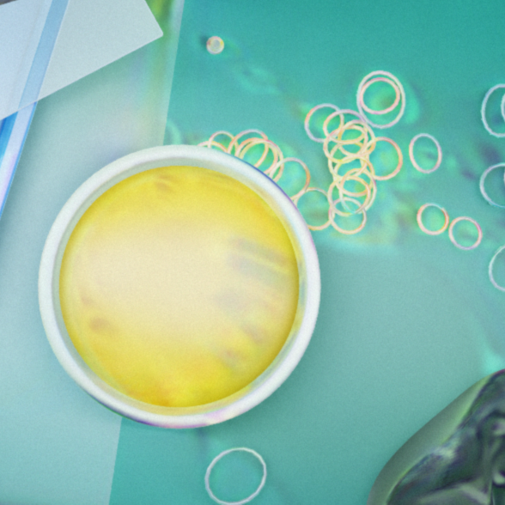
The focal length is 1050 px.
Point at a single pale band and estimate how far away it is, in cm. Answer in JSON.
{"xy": [209, 491], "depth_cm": 78.2}
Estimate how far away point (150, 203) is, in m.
0.75
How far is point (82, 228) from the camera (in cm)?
74.6
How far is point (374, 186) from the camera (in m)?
0.82
